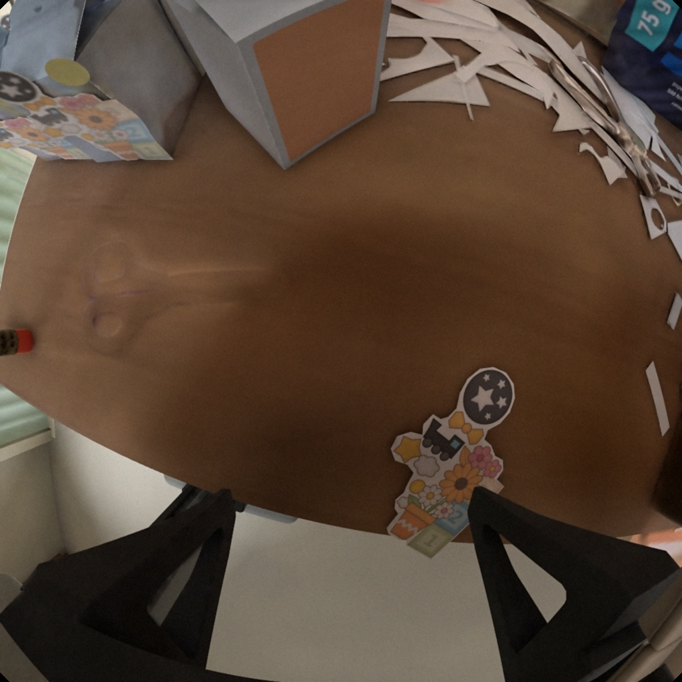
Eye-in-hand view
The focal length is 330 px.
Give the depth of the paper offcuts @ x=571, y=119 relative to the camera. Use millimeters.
147

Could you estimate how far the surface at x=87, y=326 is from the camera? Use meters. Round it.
0.16

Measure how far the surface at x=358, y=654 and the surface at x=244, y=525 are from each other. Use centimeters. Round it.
101

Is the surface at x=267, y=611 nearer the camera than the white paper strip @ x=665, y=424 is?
nope

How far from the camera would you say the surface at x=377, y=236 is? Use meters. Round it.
0.16

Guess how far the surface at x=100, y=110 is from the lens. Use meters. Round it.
0.10

